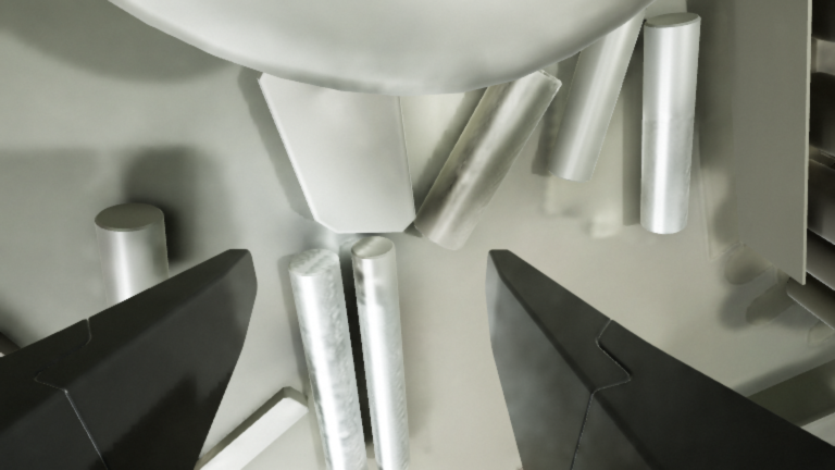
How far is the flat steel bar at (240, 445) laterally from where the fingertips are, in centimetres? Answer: 12 centimetres to the left.
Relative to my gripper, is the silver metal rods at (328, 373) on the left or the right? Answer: Left.
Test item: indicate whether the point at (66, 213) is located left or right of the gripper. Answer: Left.
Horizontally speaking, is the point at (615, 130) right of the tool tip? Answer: Yes.
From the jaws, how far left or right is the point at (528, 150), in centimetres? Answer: 8 centimetres to the right.
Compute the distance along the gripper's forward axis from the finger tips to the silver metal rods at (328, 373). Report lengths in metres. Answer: 0.15 metres.
